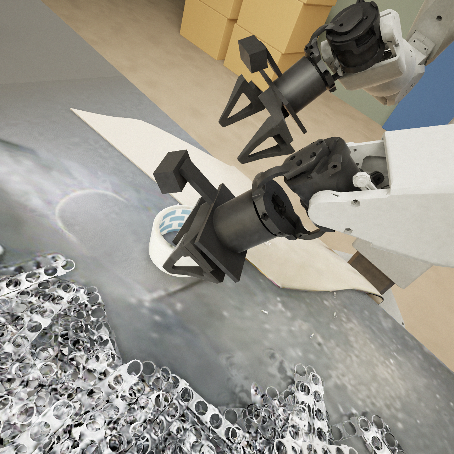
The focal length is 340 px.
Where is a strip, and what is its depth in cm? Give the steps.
Location: (298, 446)
Edge pixels: (288, 426), (306, 430)
Apparent span = sqrt((306 - 288)**2 + (430 - 426)**2) = 18 px
Actual span ~ 1.9 cm
Depth = focal length * actual span / apparent span = 340 * 1.9 / 18 = 35.9 cm
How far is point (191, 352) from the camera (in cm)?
40.0
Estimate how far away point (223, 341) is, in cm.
42.2
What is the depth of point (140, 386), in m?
0.349
